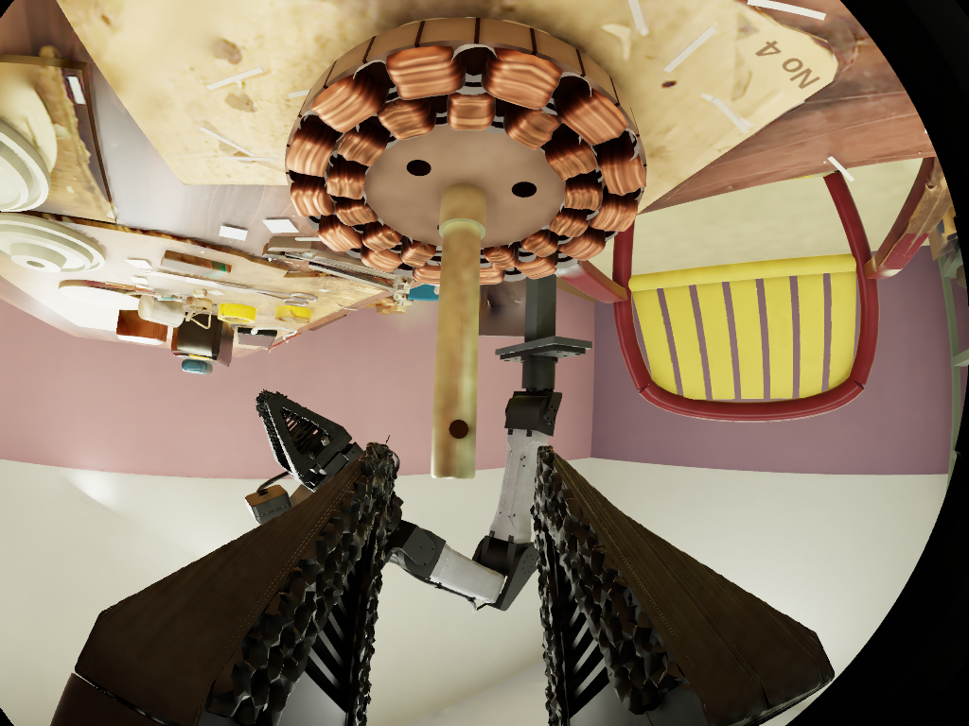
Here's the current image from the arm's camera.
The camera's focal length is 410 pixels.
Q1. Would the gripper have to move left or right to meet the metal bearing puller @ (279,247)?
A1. left

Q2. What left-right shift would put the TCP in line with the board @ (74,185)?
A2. 227 mm left

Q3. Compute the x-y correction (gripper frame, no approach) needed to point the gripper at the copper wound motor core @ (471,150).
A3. 2 mm right, then 73 mm up

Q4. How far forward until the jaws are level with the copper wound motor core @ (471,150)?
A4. 62 mm

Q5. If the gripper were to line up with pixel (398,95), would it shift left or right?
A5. left

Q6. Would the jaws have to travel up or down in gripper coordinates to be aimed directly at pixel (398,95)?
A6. up

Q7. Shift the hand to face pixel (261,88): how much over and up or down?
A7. 73 mm left, then 105 mm up

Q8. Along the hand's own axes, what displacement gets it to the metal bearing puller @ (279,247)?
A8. 133 mm left, then 20 mm up, then 185 mm forward

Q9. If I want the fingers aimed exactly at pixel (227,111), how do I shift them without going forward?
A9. 94 mm left, then 101 mm up

